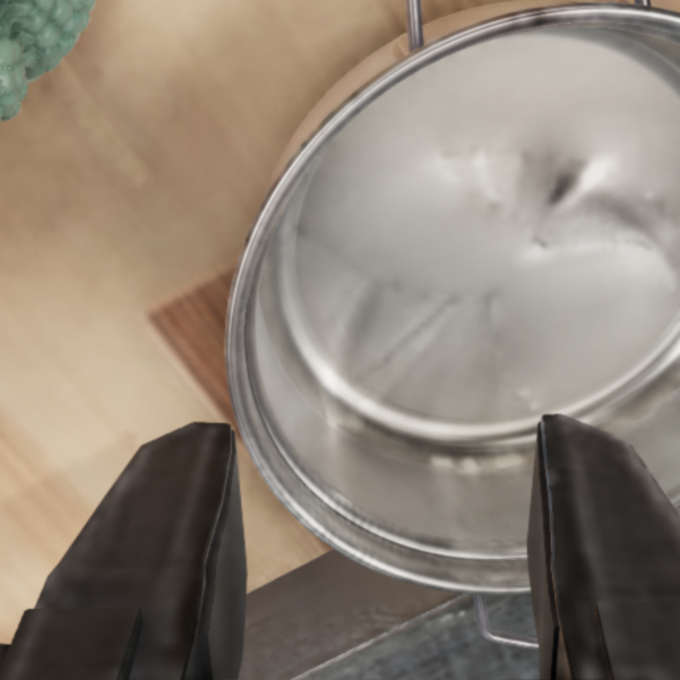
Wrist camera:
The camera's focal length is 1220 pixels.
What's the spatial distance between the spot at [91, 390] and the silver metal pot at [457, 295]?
67 millimeters.
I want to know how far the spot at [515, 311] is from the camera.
220 millimeters.
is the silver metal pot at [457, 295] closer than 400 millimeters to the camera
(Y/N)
Y.
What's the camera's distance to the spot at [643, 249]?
217 millimeters.
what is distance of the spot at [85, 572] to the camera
132 millimeters.
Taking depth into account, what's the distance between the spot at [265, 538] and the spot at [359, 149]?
85 millimeters.
